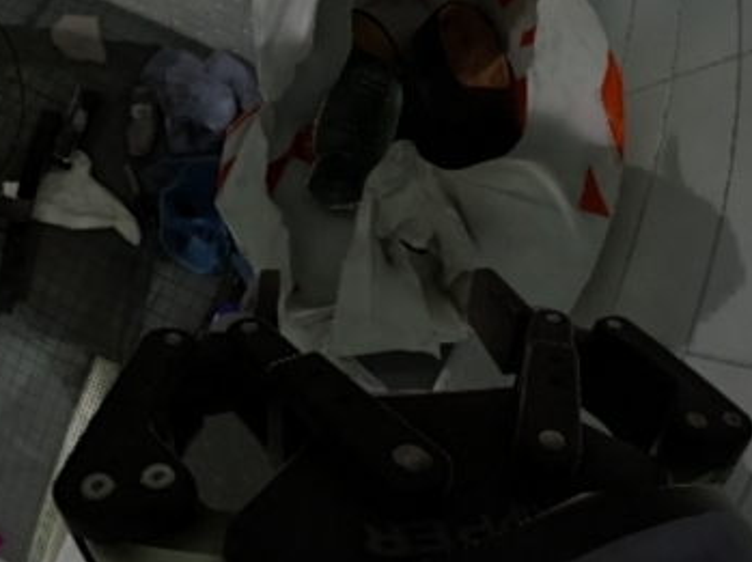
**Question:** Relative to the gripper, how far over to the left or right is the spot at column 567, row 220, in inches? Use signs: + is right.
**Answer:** +5.7

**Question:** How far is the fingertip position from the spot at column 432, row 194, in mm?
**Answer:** 110

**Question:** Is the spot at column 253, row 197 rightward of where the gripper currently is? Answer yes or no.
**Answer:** No.

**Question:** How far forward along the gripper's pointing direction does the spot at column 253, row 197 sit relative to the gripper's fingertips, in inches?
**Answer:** 5.2

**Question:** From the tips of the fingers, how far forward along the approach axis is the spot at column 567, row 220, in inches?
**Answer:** 3.9

